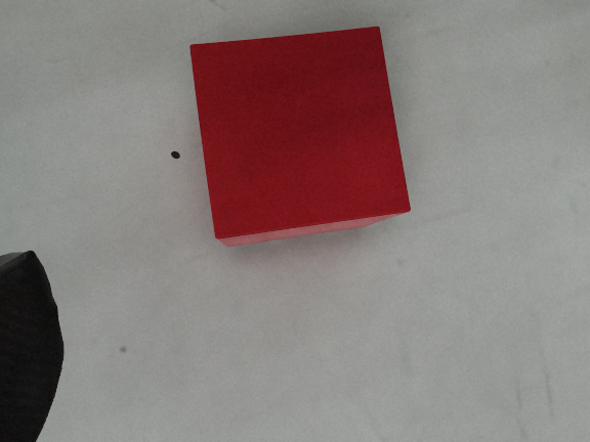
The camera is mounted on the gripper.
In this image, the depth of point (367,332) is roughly seventeen centimetres.
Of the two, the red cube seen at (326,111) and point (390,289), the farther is point (390,289).
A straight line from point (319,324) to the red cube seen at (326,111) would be eight centimetres long.
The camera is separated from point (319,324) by seventeen centimetres.
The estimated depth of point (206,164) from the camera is twelve centimetres.
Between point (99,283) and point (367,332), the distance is nine centimetres.
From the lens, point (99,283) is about sixteen centimetres away.
